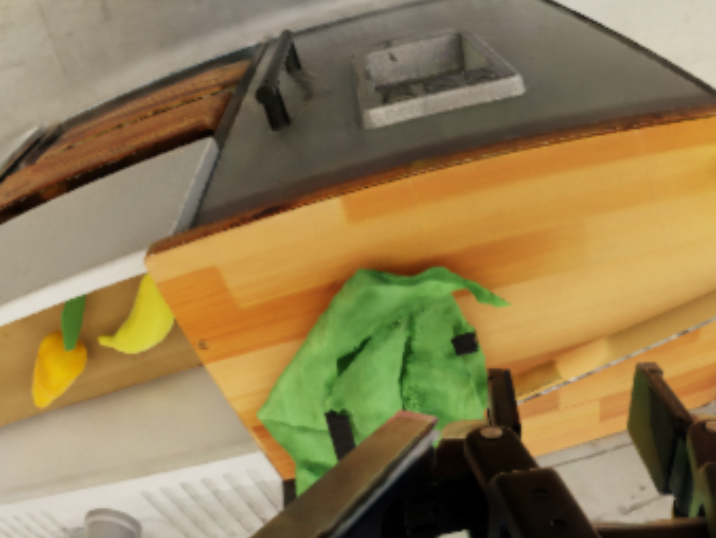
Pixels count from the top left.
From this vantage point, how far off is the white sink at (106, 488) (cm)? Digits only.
38.5
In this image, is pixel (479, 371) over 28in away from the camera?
No
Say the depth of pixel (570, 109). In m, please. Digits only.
0.317
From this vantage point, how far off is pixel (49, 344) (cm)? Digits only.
39.0
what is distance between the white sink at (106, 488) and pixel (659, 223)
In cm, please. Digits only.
41.8
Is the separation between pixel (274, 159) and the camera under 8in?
No
